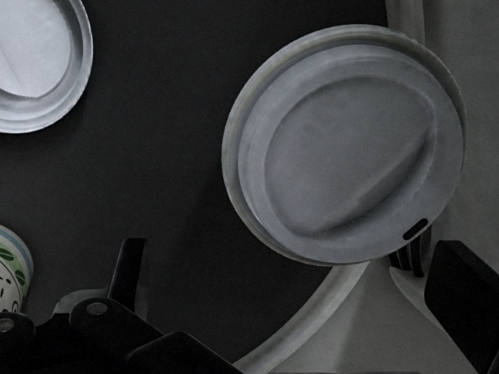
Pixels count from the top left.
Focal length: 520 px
How much up or down, in end-effector terms, separates the jaws' aim from the white lid seen at (334,113) in metres?
Answer: up by 0.038
distance from fingertips to pixel (337,118) in metres?
Answer: 0.050
Tell the distance of the fingers tips to pixel (401,251). Answer in metres.
Answer: 0.200
